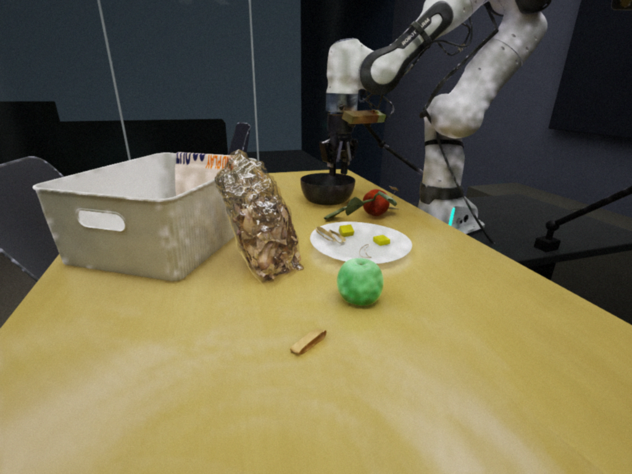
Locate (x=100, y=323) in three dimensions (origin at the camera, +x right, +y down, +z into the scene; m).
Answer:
(-0.324, 0.129, 0.532)

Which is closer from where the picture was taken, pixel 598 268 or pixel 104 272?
pixel 104 272

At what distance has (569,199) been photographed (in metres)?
2.22

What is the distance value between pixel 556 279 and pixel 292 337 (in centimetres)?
193.7

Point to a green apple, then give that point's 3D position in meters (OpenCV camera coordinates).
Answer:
(366, 289), at (0.080, 0.082, 0.559)

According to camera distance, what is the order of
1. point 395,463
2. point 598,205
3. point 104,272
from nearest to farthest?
point 395,463 < point 104,272 < point 598,205

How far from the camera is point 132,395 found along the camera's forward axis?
1.341ft

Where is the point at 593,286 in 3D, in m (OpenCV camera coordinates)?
(1.353, 0.239, 1.728)

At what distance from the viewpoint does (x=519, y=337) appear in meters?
0.52

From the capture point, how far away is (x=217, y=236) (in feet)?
2.47

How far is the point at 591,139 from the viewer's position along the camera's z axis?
2060 mm

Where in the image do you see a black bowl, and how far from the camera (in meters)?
[343, 189], 1.039 meters

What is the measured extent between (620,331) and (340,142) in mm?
736

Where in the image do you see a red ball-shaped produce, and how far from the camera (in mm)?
[374, 201], 945 mm

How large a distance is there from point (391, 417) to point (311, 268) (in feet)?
1.16

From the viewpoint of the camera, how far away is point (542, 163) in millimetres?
2372

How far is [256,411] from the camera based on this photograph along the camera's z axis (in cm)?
39.1

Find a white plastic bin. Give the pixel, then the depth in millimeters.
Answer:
(124, 203), 591 millimeters

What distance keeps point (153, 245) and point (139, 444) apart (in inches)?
13.45

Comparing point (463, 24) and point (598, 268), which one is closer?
point (463, 24)

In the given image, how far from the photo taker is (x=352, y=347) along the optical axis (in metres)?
0.49
